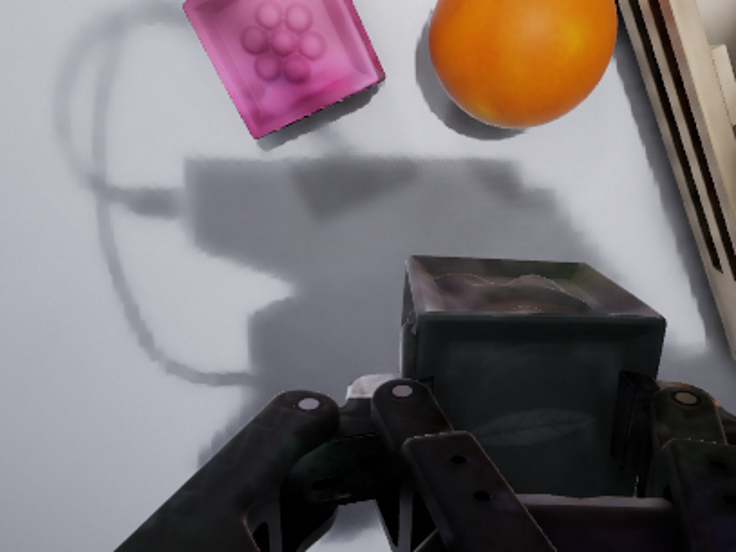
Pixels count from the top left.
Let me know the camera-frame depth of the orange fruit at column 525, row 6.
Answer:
20.4 centimeters
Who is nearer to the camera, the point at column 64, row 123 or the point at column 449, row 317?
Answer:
The point at column 449, row 317
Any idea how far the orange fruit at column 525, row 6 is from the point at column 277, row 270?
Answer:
17.5 centimeters
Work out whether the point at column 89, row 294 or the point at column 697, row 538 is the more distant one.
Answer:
The point at column 89, row 294
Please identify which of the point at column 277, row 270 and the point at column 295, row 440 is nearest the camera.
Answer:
The point at column 295, row 440
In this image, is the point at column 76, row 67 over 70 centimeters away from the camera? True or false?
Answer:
False
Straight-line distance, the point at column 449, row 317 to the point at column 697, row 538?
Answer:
6.3 centimeters
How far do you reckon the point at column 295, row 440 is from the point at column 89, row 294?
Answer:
26.1 centimeters
